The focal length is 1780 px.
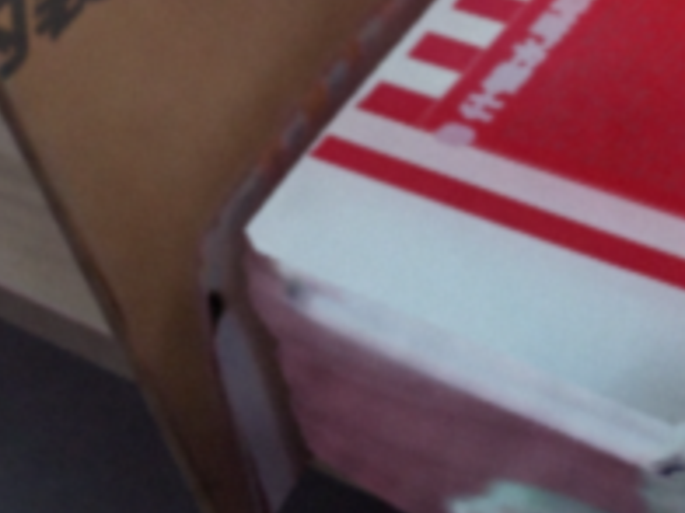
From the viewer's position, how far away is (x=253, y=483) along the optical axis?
1.909ft

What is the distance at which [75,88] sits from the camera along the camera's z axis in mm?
464

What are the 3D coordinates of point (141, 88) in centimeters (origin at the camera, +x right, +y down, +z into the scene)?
(-5.5, -4.6, 48.8)

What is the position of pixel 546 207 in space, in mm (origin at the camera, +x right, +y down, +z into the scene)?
(58, -14, 503)

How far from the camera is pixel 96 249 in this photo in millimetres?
485

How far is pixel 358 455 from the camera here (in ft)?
1.881

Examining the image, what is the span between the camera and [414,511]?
1.908 feet

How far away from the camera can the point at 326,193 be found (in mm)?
519

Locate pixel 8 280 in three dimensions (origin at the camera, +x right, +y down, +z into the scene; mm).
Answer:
(-128, 9, 687)

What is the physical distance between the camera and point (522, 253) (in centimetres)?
49.5

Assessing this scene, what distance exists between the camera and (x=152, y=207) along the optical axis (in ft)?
1.649

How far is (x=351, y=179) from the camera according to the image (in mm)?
520
